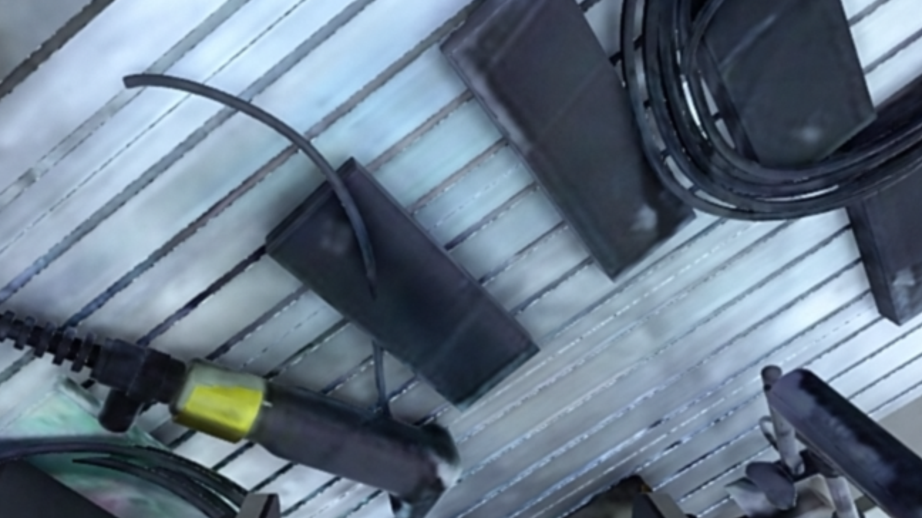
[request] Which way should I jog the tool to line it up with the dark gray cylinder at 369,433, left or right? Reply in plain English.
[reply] The lateral correction needed for the dark gray cylinder at 369,433 is to the left.
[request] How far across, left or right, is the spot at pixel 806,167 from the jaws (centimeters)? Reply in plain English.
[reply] In the left-right direction, the spot at pixel 806,167 is displaced from the claw by 19cm to the right.
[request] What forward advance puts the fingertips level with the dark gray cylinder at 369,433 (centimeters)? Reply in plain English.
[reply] The approach depth from the fingertips to the dark gray cylinder at 369,433 is about 20cm.
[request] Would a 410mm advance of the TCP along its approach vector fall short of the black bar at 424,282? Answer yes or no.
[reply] no
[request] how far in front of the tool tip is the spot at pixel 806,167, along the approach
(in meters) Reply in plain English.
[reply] The remaining forward travel before the fingers are even with the spot at pixel 806,167 is 0.21m.
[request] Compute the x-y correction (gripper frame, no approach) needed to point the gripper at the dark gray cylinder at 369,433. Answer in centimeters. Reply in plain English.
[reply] Aligning the claw with the dark gray cylinder at 369,433 in the tool frame takes 3cm to the left and 6cm down.
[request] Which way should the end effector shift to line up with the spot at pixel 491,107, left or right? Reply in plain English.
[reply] For alignment with the spot at pixel 491,107, the direction of travel is right.
